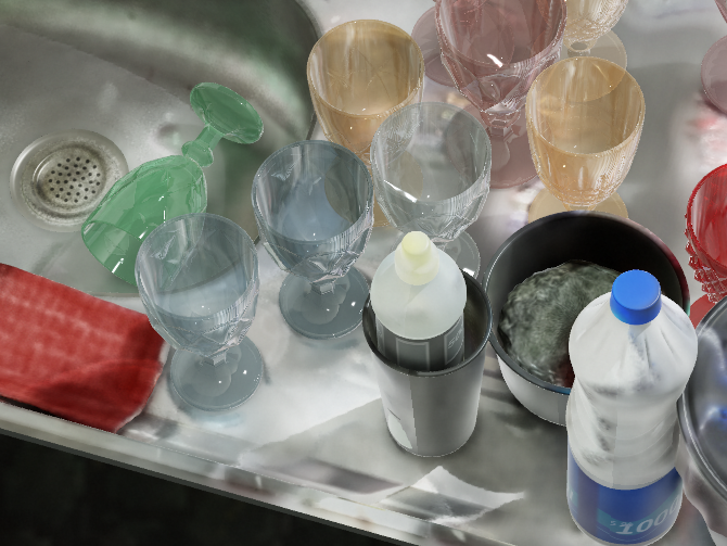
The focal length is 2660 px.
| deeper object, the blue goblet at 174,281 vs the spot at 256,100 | The spot at 256,100 |
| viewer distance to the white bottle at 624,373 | 1.6 m |
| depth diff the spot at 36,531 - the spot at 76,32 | 0.6 m |
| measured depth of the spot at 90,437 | 1.8 m |
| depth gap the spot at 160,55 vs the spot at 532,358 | 0.3 m |
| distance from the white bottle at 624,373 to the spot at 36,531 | 1.2 m |
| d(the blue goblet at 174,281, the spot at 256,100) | 0.4 m |
